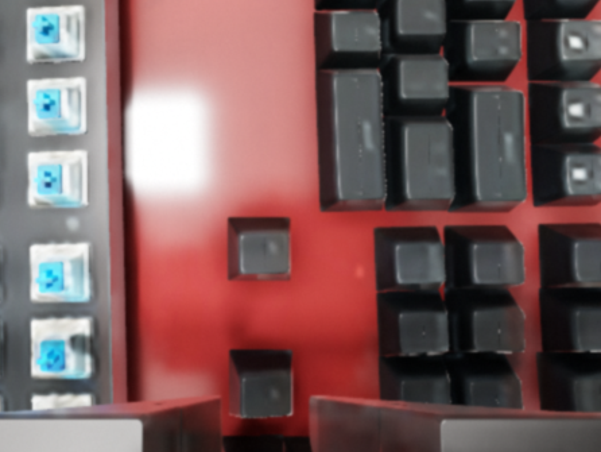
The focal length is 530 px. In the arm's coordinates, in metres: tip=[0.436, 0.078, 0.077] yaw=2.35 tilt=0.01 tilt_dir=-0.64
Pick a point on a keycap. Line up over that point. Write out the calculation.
Keycap: pixel (267, 377)
Going straight down, the gripper lands at: (264, 395)
Offset right in the image ≈ 0.001 m
Offset up in the image ≈ 0.005 m
Image right, in the arm's axes = (cos(yaw), sin(yaw)) = (cos(2.35), sin(2.35)) = (-0.703, 0.711)
Image up, in the arm's axes = (-sin(yaw), cos(yaw)) = (-0.711, -0.703)
Move = offset right * image right + offset up * image up = 0.001 * (-0.703, 0.711) + 0.005 * (-0.711, -0.703) = (-0.004, -0.003) m
Goal = tip + move = (0.436, 0.078) + (-0.004, -0.003) = (0.432, 0.075) m
Length of the move = sqrt((-0.004)^2 + (-0.003)^2) = 0.005 m
Lined up before the move (within 0.02 m)? 0.005 < 0.02, so yes
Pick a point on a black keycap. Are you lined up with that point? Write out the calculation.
Black keycap: pixel (402, 259)
Going straight down, the gripper lands at: (264, 395)
Offset right in the image ≈ 0.038 m
Offset up in the image ≈ 0.036 m
Image right, in the arm's axes = (cos(yaw), sin(yaw)) = (cos(2.35), sin(2.35)) = (-0.703, 0.711)
Image up, in the arm's axes = (-sin(yaw), cos(yaw)) = (-0.711, -0.703)
Move = offset right * image right + offset up * image up = 0.038 * (-0.703, 0.711) + 0.036 * (-0.711, -0.703) = (-0.052, 0.002) m
Goal = tip + move = (0.436, 0.078) + (-0.052, 0.002) = (0.384, 0.080) m
Length of the move = sqrt((-0.052)^2 + 0.002^2) = 0.052 m
Lined up (within 0.02 m)? 0.052 >= 0.02, so no
